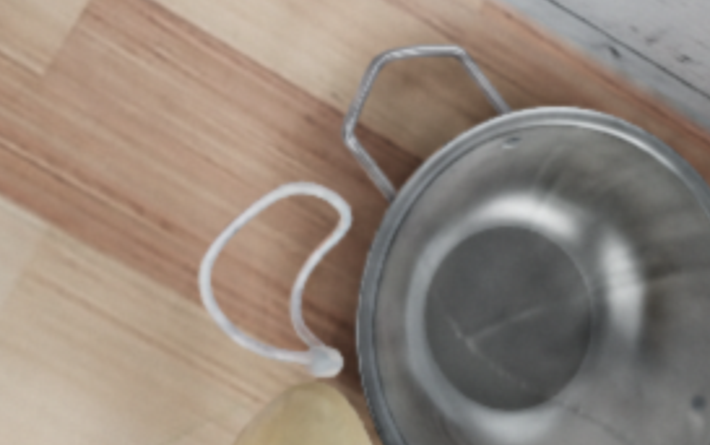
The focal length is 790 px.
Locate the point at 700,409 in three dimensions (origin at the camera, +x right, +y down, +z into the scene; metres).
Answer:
(0.082, 0.044, 0.203)

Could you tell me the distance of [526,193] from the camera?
21.3 cm

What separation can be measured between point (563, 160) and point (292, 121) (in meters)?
0.069

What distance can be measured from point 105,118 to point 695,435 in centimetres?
16.0

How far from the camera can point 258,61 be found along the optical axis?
7.86 inches

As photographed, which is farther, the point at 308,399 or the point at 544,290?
the point at 544,290

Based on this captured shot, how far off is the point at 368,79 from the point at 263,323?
0.066 meters

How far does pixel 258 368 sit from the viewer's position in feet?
0.648

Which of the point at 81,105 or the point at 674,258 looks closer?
the point at 81,105

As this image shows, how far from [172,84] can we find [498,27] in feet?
0.297

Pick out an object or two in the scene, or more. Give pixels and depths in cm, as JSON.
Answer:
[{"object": "silver metal container", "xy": [479, 277], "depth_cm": 21.3}]

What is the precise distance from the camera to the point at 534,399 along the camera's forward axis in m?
0.215

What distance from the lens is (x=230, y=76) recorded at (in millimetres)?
197

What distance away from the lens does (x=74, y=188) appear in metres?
0.186

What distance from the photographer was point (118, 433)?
0.188 m

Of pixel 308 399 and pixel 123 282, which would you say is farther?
pixel 123 282

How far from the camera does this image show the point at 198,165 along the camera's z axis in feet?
0.639

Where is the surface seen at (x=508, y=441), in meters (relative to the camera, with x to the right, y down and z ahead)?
(0.038, 0.054, 0.210)
